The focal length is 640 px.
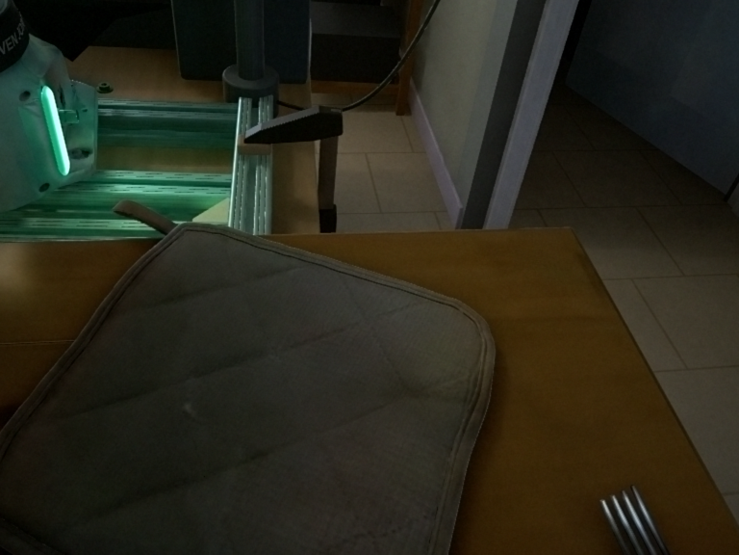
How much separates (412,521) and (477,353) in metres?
0.103

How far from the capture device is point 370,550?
266mm

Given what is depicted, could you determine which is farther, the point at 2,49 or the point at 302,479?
the point at 2,49

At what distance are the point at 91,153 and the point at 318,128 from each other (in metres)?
0.208

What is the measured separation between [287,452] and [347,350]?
66 mm

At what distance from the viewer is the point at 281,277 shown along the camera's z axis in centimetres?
37.4

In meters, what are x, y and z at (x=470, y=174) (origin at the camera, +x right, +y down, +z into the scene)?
(0.269, -0.274, 1.731)

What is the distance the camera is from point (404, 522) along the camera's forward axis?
10.92 inches

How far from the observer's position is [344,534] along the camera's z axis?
27.0cm

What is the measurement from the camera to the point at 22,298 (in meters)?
0.356

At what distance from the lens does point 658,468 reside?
323 millimetres

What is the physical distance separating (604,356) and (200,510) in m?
0.235

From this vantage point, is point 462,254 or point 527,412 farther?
point 462,254

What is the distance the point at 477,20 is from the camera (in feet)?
5.358

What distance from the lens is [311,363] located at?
1.087 feet

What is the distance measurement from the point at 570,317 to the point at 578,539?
0.452 feet

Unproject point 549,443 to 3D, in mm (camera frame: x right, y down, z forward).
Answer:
(91, 83, 326)

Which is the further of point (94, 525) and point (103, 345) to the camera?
point (103, 345)

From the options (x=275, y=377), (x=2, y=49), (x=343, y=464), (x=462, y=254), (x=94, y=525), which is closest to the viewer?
(x=94, y=525)

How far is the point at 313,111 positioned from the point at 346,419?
0.380m

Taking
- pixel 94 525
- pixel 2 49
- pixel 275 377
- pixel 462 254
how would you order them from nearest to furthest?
pixel 94 525 < pixel 275 377 < pixel 462 254 < pixel 2 49

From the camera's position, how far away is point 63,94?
1.930 ft

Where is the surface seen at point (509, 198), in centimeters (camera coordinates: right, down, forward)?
(38.0, -21.6, 176.2)
